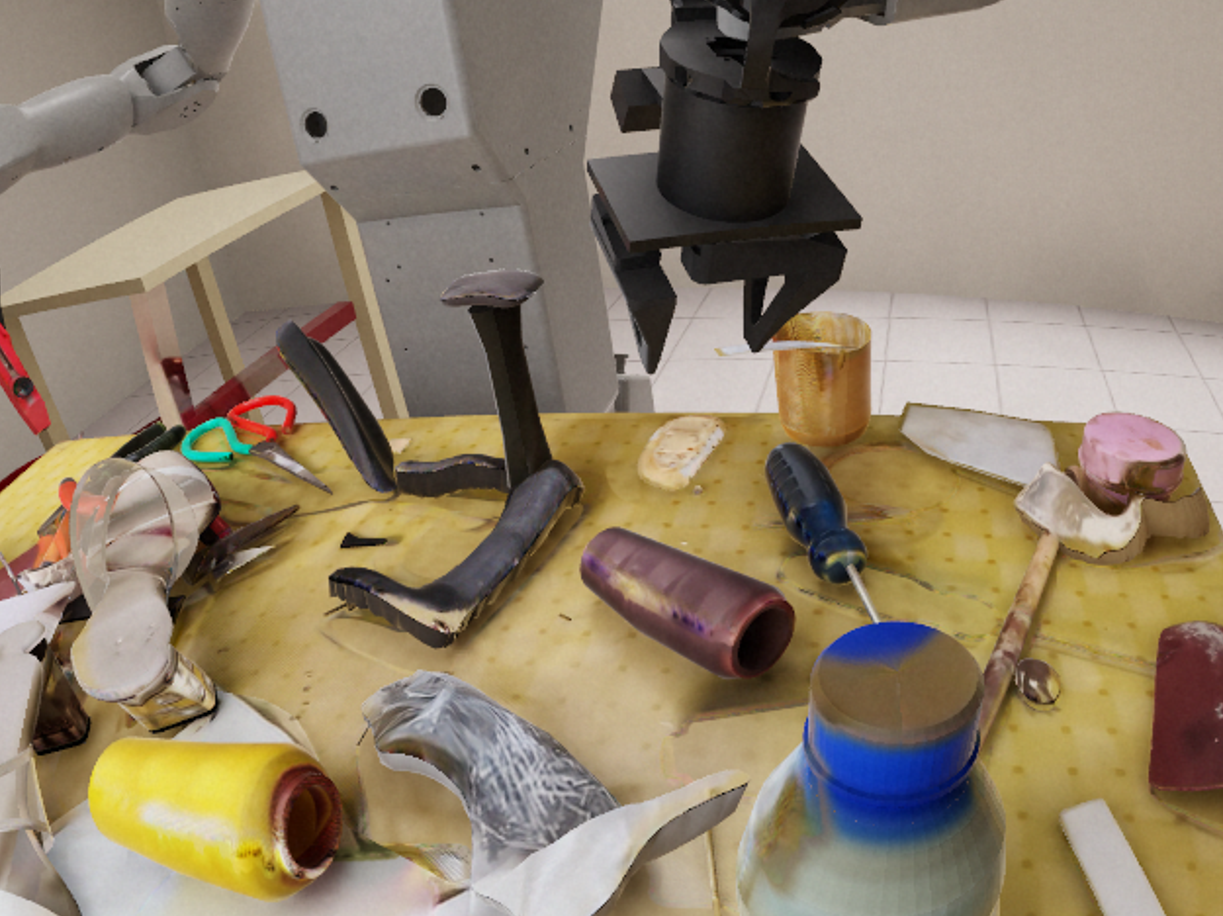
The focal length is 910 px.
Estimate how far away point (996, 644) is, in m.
0.42
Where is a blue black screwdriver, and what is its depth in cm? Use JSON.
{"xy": [809, 507], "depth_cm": 50.3}
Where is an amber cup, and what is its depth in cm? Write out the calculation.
Pixel: (820, 392)
Opposite edges: (775, 379), (870, 377)
Size in the image = sqrt((870 - 775)^2 + (379 - 377)^2) = 95 px
Actual size: about 6.4 cm
Distance from the camera = focal length * actual size / size in the image = 910 * 6.4 / 95 = 61.3 cm
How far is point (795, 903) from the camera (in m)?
0.18
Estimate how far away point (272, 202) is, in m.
1.68
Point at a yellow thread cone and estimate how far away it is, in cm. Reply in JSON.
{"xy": [206, 799], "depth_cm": 33.7}
